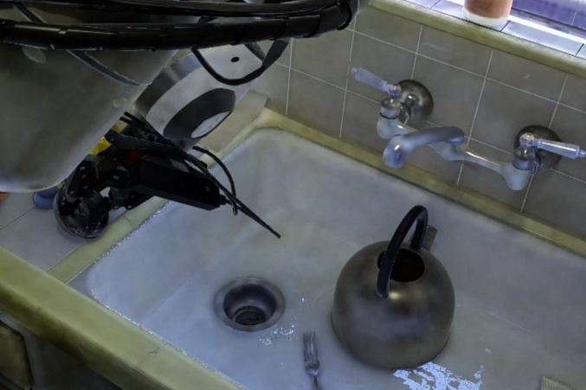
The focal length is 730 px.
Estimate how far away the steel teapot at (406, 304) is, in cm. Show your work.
Actual span ≈ 19.6 cm
Edges: (361, 248), (442, 350)
Span in pixels = √((442 - 361)² + (350 - 248)²) = 130 px
Depth = focal length × actual span / span in pixels = 730 × 19.6 / 130 = 110.1 cm
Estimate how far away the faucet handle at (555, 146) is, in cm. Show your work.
Actual span ≈ 8.5 cm
Edges: (520, 138), (585, 153)
Span in pixels = √((585 - 520)² + (153 - 138)²) = 67 px
Depth = focal length × actual span / span in pixels = 730 × 8.5 / 67 = 92.6 cm
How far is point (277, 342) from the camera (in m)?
1.120
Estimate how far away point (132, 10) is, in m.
0.347
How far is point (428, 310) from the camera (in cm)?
105.9
